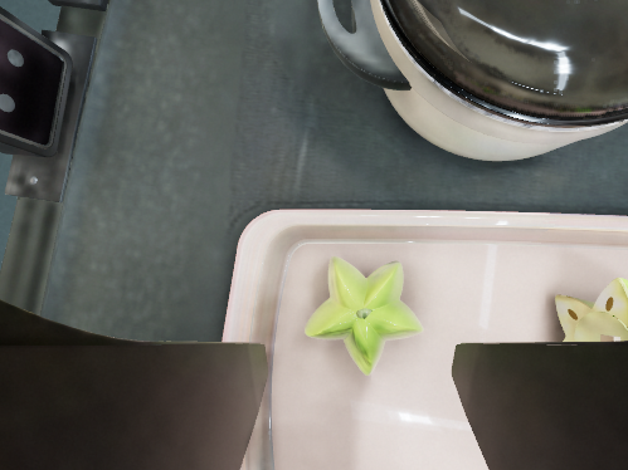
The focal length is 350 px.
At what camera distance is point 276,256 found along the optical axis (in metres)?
0.152

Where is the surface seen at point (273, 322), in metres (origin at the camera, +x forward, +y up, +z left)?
(0.154, -0.038, 0.016)

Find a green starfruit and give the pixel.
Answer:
(374, 317)

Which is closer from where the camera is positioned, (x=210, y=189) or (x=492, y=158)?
(x=492, y=158)

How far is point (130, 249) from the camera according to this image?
0.166m

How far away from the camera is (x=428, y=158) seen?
157 millimetres

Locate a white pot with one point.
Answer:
(495,135)

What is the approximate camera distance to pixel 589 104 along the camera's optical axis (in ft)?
0.292

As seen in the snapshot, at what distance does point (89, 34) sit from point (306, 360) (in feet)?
0.601

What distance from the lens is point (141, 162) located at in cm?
16.9

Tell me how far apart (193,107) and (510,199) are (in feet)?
0.499

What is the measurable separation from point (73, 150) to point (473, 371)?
0.190 m

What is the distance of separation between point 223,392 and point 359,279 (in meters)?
0.073

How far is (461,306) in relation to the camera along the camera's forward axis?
0.484 ft

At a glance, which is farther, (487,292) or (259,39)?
(259,39)

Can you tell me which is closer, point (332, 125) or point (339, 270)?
point (339, 270)

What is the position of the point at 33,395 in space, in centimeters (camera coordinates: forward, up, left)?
(3.1, -1.3, 2.3)

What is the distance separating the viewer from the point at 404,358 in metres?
0.148

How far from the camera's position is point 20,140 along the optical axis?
0.497 ft
